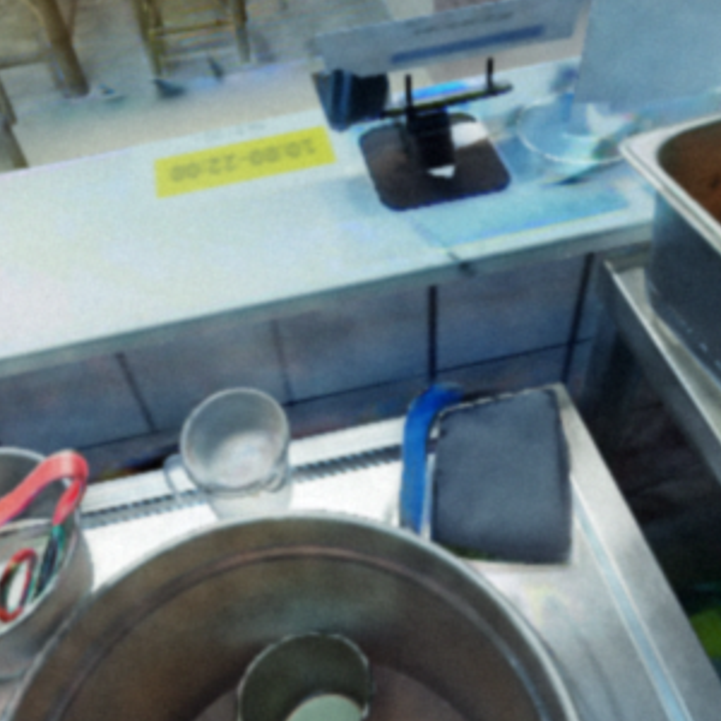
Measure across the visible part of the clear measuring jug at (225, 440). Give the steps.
Real span ≈ 10.3 cm
Edges: (224, 391), (229, 516)
Apparent span = √((229 - 224)² + (516 - 391)²) = 125 px
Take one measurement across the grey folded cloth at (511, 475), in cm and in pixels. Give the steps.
Real span ≈ 11.6 cm
Edges: (433, 475), (568, 475)
Apparent span = 568 - 433 = 135 px
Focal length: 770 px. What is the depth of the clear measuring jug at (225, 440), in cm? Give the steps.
Depth = focal length × real span / apparent span = 770 × 10.3 / 125 = 63.4 cm
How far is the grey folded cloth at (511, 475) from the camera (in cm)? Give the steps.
Depth = focal length × real span / apparent span = 770 × 11.6 / 135 = 66.2 cm
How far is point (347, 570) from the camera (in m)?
0.685
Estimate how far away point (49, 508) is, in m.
0.692
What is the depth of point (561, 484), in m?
0.653
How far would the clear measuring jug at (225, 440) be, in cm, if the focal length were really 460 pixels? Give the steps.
Depth = focal length × real span / apparent span = 460 × 10.3 / 125 = 37.9 cm
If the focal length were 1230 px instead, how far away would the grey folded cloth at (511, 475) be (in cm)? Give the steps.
Depth = focal length × real span / apparent span = 1230 × 11.6 / 135 = 105.7 cm
